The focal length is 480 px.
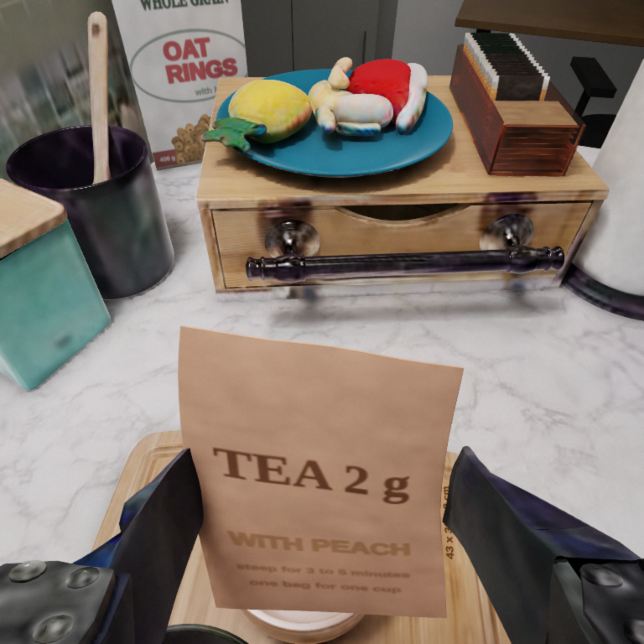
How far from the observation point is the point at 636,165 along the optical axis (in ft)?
1.511

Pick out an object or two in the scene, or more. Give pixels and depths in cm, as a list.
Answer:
- cream plush toy (323,96): 52.5 cm
- paper towel holder (628,305): 53.2 cm
- peach tea bag (360,472): 11.7 cm
- brown tea box (487,137): 48.3 cm
- yellow plush pineapple (268,120): 48.3 cm

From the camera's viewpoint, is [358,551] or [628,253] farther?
[628,253]

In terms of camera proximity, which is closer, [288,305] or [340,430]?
[340,430]

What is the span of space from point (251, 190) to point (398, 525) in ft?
1.276

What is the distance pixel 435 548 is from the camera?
12.7 cm

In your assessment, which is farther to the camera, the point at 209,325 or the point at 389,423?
the point at 209,325

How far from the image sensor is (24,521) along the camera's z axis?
378mm

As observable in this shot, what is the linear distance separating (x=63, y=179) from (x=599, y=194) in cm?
57.6

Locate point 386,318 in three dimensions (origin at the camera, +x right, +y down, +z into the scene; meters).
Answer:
(0.072, -0.004, 0.533)

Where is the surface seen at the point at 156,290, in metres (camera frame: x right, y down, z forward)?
(-0.193, -0.037, 0.558)

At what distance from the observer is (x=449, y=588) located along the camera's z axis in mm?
331

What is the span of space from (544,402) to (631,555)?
424 mm

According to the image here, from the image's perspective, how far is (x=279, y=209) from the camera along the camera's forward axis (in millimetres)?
461

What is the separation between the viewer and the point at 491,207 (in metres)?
0.473

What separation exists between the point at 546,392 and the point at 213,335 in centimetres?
44.0

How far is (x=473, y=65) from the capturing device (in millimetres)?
553

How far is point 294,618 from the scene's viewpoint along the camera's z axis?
1.023 feet
